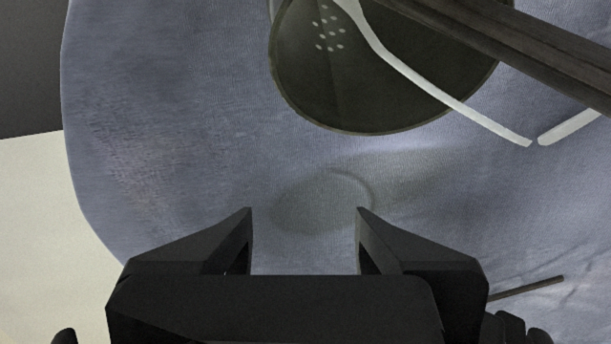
the white plastic spoon at (581, 118) horizontal side vs hand	right
required lateral move for the chopstick at (528, 48)	right
pixel (341, 48) distance (gripper tips)	0.097 m
horizontal and vertical gripper correction for pixel (516, 139)	right: 0.076 m, up: 0.031 m
